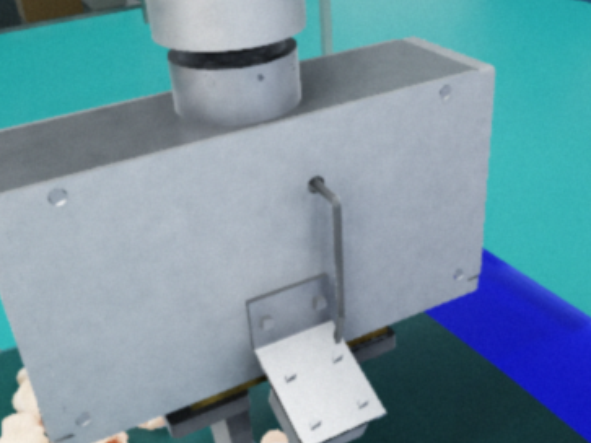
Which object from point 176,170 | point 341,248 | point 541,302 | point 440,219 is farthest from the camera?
point 541,302

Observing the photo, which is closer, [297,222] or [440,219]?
[297,222]

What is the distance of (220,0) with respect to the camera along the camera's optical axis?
17.5 centimetres

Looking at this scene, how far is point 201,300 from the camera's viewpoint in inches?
8.09

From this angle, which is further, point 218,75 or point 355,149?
point 355,149

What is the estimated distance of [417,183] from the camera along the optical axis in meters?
0.225

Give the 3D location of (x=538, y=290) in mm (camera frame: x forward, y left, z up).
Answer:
(1020, -342, -98)

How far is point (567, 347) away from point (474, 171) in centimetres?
76.0

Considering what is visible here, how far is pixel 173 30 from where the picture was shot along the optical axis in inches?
7.16

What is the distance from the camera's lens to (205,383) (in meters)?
0.219

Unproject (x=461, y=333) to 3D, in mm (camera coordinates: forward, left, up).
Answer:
(959, -220, -148)

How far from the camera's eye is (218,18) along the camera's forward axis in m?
0.177

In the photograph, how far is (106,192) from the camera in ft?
0.586

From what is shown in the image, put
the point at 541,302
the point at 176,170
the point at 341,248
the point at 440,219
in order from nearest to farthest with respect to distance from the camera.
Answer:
1. the point at 176,170
2. the point at 341,248
3. the point at 440,219
4. the point at 541,302

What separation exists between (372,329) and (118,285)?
0.092 m

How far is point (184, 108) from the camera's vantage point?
0.649ft

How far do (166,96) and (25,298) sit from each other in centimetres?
7.3

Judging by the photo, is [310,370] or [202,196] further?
[310,370]

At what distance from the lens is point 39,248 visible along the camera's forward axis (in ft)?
0.579

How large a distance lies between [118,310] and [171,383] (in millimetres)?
33

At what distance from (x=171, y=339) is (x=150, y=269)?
25 millimetres

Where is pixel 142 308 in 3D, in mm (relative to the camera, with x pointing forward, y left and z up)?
(198, 42, -24)
